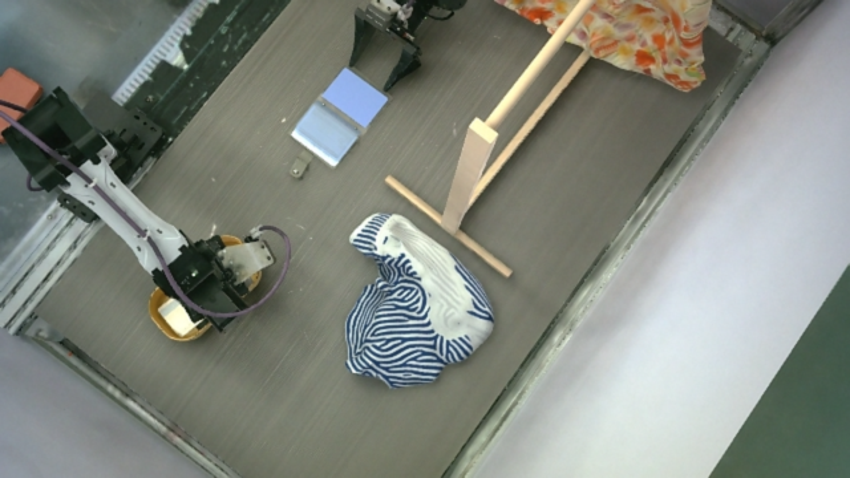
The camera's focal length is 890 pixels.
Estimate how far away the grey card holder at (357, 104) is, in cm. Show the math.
Actual size ≈ 21.9 cm
Opposite edges: (290, 174), (371, 79)
Size in the image = √((371 - 290)² + (174 - 79)²) = 125 px
Distance from the camera = focal length · actual size / size in the image = 890 · 21.9 / 125 = 155.9 cm
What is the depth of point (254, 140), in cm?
153.2
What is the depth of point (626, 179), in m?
1.54
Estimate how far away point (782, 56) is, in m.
1.45
